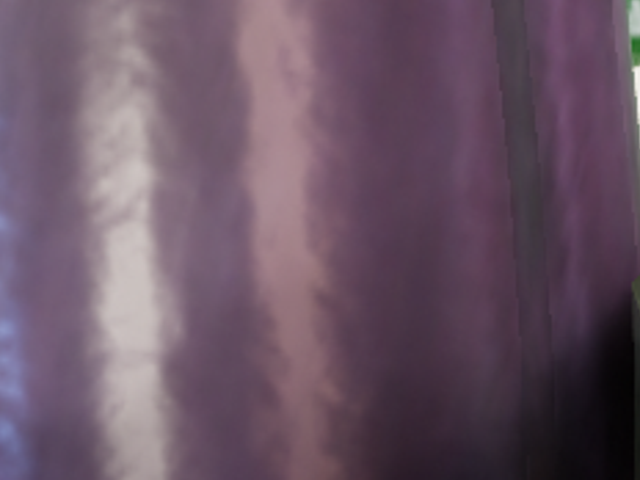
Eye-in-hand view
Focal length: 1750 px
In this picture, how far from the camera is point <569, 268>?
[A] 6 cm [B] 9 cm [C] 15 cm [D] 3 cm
[B]
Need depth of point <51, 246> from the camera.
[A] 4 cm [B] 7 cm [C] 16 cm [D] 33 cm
[B]
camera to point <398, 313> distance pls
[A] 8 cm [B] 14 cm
[A]
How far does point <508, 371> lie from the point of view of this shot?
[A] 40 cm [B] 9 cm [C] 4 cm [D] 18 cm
[B]
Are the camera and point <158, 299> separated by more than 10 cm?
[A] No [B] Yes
[A]
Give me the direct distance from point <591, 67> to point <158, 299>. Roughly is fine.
3 cm
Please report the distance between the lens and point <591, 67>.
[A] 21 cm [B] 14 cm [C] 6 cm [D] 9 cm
[D]
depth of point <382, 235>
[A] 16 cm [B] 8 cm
[B]
